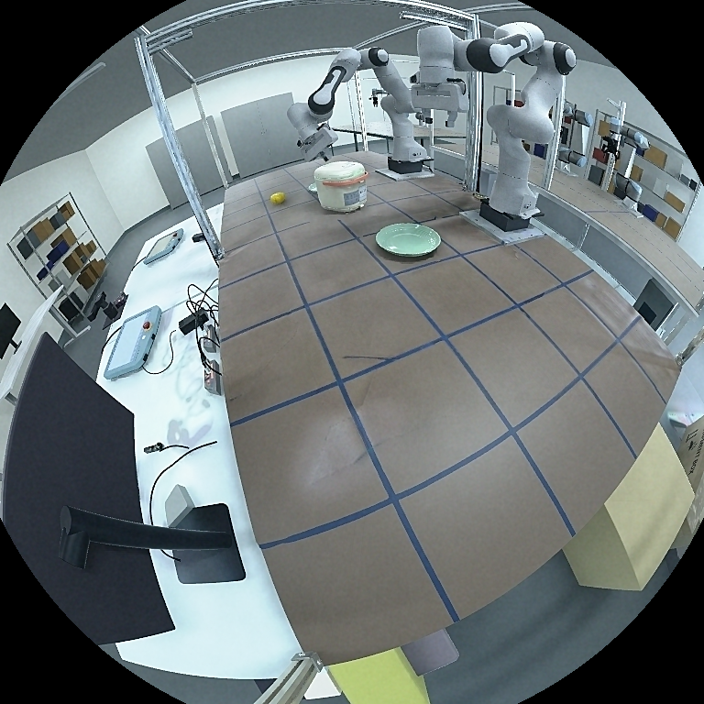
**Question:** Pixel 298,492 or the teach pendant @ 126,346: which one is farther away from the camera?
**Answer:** The teach pendant @ 126,346.

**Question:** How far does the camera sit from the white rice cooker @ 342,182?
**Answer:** 84.0 cm.

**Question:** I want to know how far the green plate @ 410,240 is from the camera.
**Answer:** 77.6 cm.

